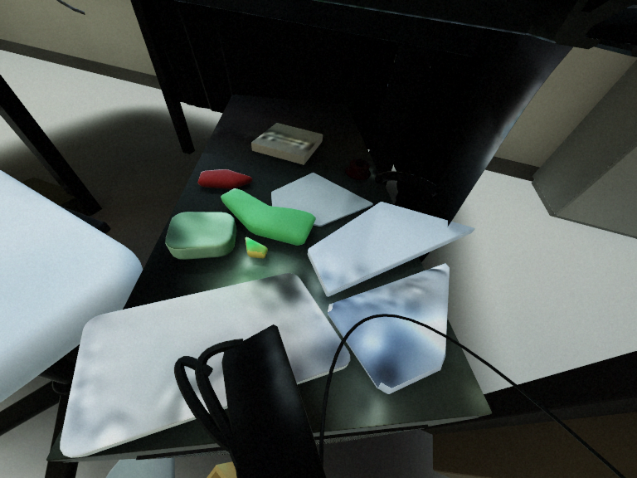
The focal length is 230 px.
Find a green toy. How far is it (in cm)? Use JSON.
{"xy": [296, 232], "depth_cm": 19.9}
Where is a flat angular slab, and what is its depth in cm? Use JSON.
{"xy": [386, 361], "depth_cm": 13.7}
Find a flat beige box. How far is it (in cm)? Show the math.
Location: (292, 144)
Edges: (259, 136), (315, 150)
Span in the image = √((315 - 259)² + (150 - 136)²) = 58 px
Real span ≈ 8.1 cm
Distance from the camera = focal length × real span / span in the image = 230 × 8.1 / 58 = 32.1 cm
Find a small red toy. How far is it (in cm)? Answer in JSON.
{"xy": [224, 182], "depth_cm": 24.8}
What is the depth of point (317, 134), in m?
0.35
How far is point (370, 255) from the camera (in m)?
0.20
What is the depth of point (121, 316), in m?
0.14
